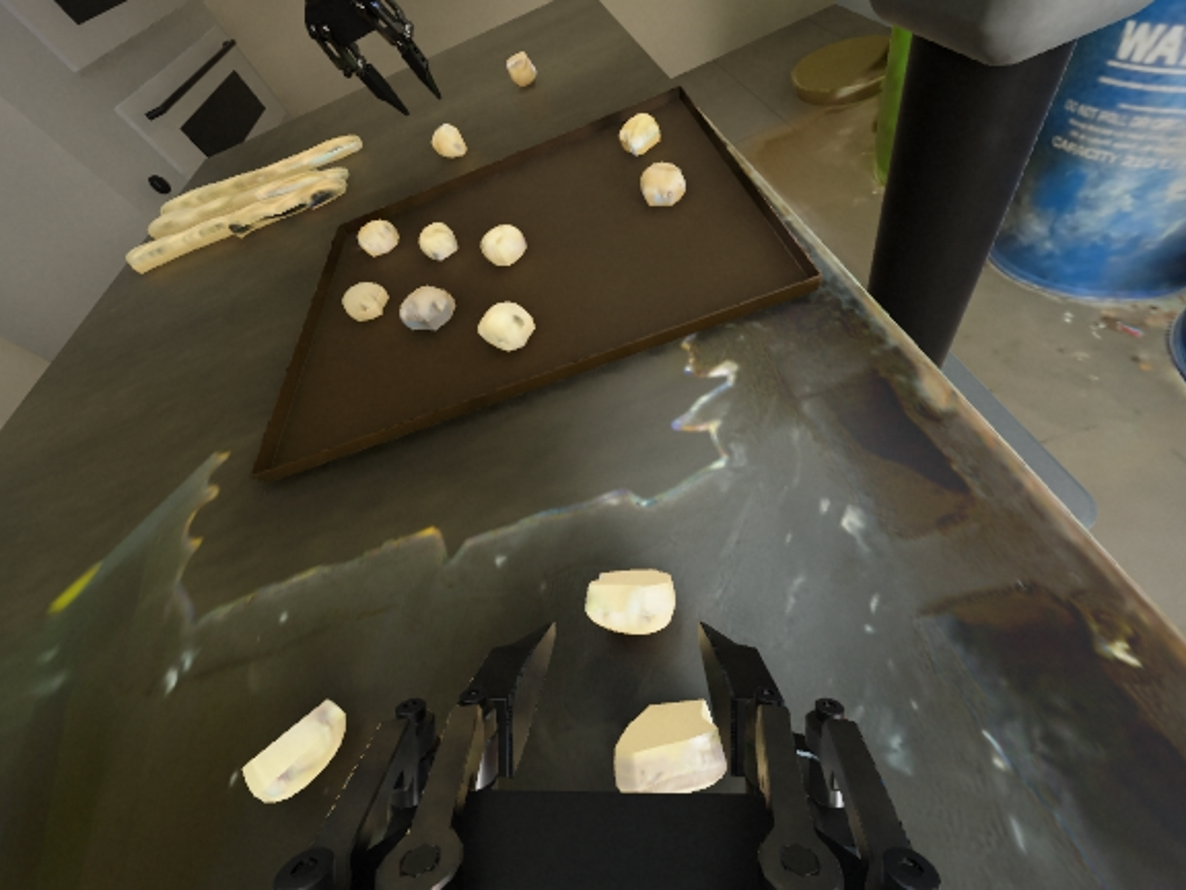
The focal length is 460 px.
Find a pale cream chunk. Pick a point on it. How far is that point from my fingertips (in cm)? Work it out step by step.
Where the fingertips would meet: pixel (626, 630), depth ≈ 17.4 cm
Pale cream chunk: pixel (639, 612), depth ≈ 20.3 cm
Forward = object depth − fingertip depth = 20.3 − 17.4 = 2.9 cm
Right of the fingertips ≈ 0.5 cm
Down from the fingertips ≈ 0.4 cm
Total distance = √(forward² + right² + down²) = √(2.9² + 0.5² + 0.4²) = 3.0 cm
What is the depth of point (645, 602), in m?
0.203
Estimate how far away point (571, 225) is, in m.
0.457
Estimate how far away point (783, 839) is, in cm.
6.6
